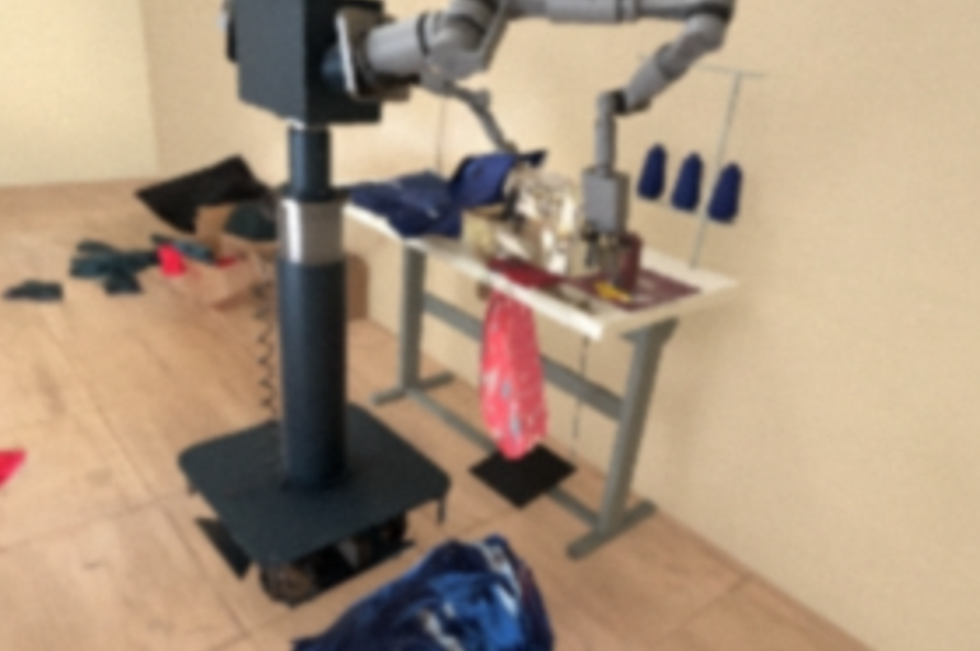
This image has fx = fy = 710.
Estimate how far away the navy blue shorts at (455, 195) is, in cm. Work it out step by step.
Real size: about 42.4 cm
Edge pixels: (392, 230), (539, 150)
Size in the image = sqrt((539 - 392)^2 + (230 - 150)^2) = 167 px
Distance = focal length * real size / size in the image = 710 * 42.4 / 167 = 180.3 cm
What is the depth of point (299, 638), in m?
1.63
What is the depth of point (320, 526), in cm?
160.5
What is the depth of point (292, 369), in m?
1.59
